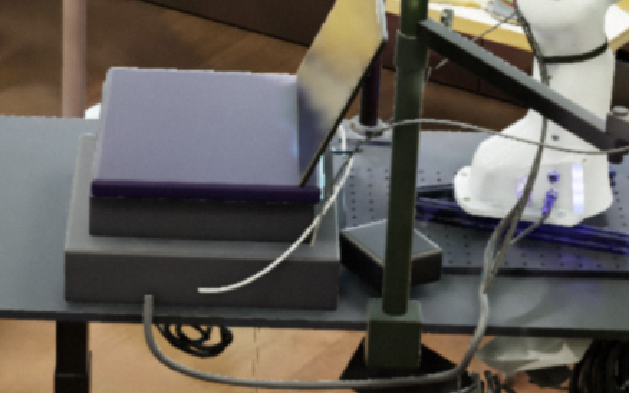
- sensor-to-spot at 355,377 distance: 3.6 m
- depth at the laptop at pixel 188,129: 3.6 m
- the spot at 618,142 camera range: 3.0 m
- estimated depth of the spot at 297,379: 4.9 m
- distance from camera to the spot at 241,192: 3.4 m
